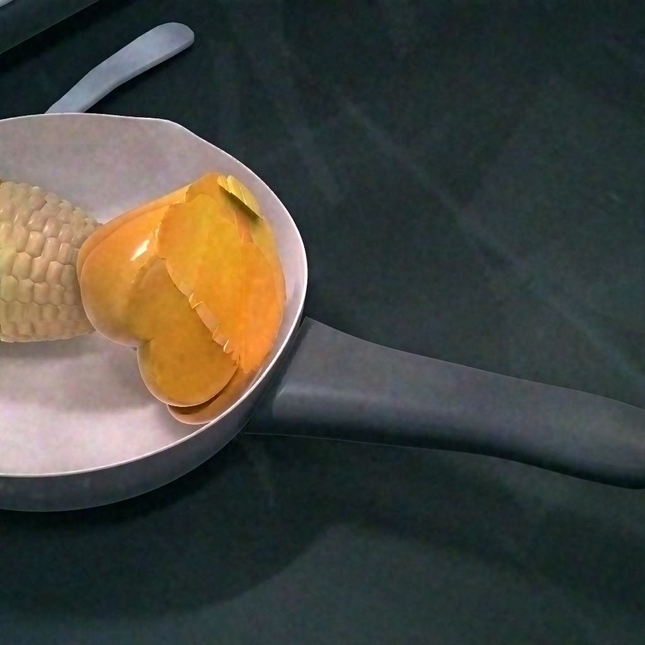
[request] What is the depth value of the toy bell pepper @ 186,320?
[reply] 28.4 centimeters
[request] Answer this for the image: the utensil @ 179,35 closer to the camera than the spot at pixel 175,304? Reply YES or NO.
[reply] NO
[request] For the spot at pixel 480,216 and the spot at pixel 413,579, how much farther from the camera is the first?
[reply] 8.0 centimeters
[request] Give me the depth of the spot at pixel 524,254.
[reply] 36.5 centimeters
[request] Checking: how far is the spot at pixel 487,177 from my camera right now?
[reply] 38.5 centimeters
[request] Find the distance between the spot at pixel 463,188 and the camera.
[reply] 38.2 centimeters
